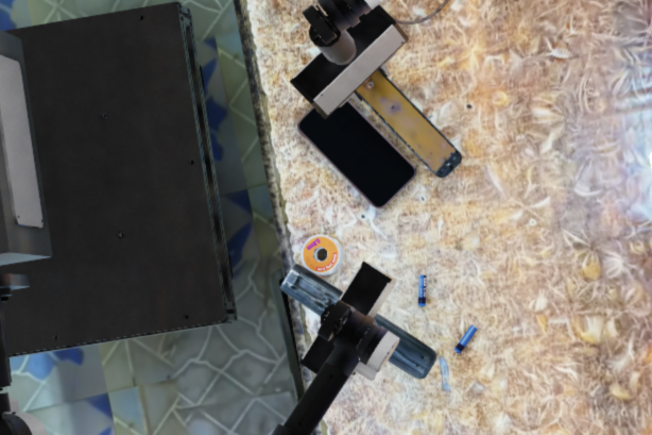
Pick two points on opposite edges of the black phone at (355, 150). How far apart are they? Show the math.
True span ~ 7.8 cm
Edge pixels: (336, 170), (377, 128)
Apparent span = sqrt((377 - 336)**2 + (170 - 128)**2) = 59 px
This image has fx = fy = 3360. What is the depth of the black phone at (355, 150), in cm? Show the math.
Depth = focal length * true span / apparent span = 3360 * 7.8 / 59 = 444.2 cm
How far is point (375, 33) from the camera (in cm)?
434.0
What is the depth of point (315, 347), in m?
4.28
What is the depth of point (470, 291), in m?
4.50
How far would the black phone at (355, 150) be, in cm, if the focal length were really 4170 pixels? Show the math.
Depth = focal length * true span / apparent span = 4170 * 7.8 / 59 = 551.3 cm
